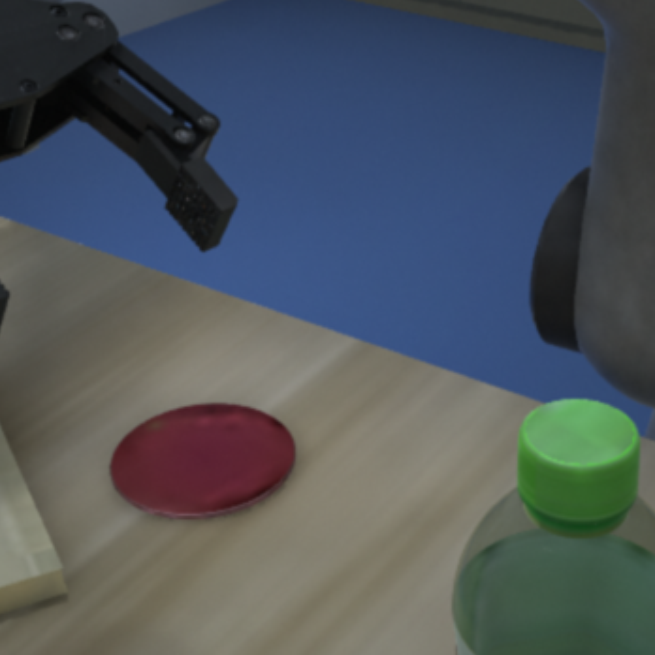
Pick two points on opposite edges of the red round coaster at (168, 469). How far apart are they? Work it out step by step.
Actual size ≈ 9.0 cm
Opposite edges: (111, 461), (295, 461)
Size in pixels = 295 - 111 = 184 px
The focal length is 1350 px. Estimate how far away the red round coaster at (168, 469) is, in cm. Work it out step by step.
Depth = focal length * actual size / size in pixels = 1350 * 9.0 / 184 = 66.0 cm
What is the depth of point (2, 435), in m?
0.657
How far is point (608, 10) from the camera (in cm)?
60.4
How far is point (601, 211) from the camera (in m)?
0.687
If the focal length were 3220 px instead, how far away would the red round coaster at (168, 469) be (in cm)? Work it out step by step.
Depth = focal length * actual size / size in pixels = 3220 * 9.0 / 184 = 157.5 cm
